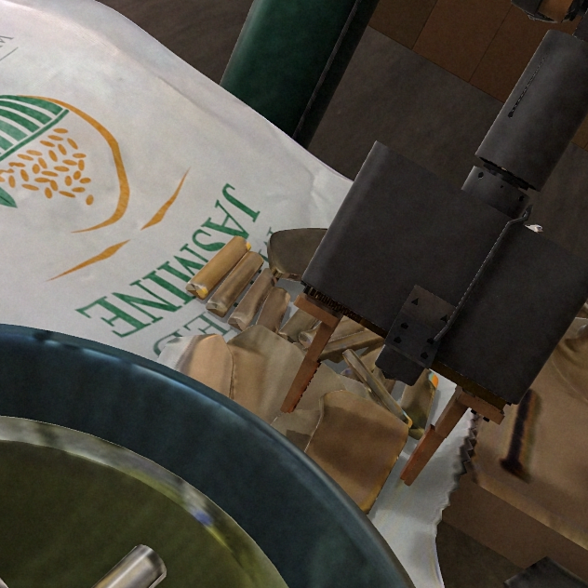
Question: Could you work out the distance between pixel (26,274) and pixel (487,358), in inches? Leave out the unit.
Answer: 11.6

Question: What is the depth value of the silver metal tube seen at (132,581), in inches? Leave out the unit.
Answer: 13.7

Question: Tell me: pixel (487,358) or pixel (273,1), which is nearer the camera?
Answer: pixel (487,358)

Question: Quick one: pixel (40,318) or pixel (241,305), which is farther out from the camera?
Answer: pixel (241,305)

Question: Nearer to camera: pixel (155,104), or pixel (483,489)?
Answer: pixel (483,489)

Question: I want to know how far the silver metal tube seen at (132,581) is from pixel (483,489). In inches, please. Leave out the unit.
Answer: 12.1

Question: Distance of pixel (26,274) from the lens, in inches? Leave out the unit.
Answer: 25.0

